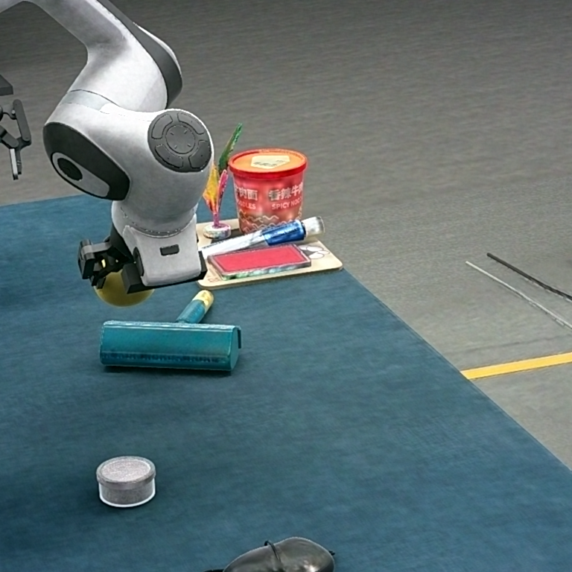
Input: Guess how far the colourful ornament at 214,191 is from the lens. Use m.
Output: about 2.50m
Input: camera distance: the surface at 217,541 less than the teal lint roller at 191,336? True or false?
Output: true
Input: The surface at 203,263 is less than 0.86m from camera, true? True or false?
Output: false
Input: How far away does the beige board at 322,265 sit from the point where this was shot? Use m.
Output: about 2.40m
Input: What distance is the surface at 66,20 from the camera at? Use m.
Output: about 1.75m
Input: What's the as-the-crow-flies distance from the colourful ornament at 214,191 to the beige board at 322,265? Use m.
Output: about 0.22m
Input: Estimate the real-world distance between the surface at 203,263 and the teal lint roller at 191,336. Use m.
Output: about 0.24m
